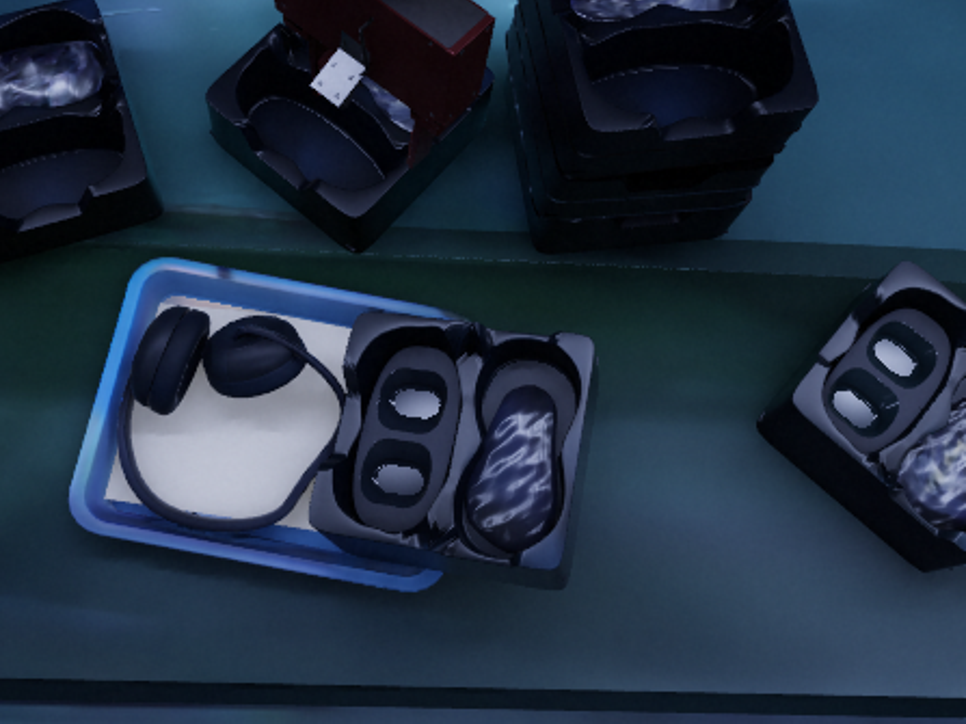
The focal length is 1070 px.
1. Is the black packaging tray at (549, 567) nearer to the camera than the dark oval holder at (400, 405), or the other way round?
the black packaging tray
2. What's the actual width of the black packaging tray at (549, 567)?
21.4 cm
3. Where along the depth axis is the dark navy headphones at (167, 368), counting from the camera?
90.6 cm
